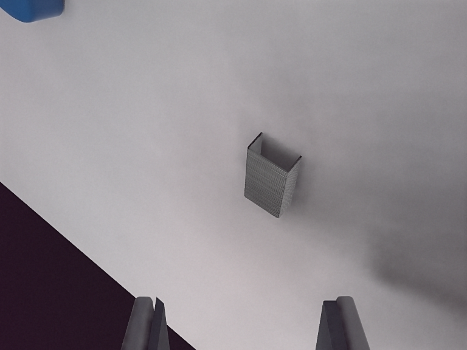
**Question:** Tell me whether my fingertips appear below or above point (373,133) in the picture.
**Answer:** In the picture, the fingertips are below point (373,133).

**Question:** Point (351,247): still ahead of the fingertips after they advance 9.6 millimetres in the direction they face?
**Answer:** Yes.

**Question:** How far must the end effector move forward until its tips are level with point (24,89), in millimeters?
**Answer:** About 124 millimetres, forward only.

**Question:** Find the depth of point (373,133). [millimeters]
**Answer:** Looks like 96 millimetres.

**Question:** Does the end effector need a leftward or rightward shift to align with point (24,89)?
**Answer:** Pretty sure it's left.

